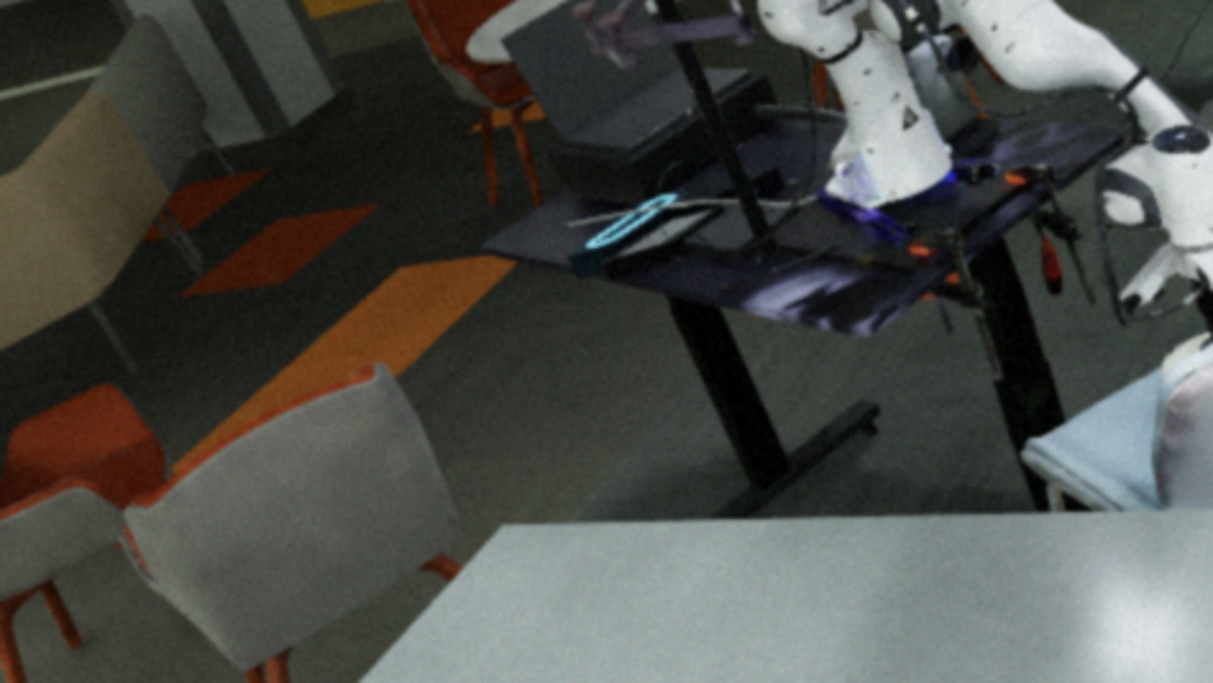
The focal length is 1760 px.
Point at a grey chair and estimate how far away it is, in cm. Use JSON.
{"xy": [356, 464], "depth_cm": 314.5}
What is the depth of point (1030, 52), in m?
2.202
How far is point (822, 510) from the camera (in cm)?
378.8
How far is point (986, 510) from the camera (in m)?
3.562
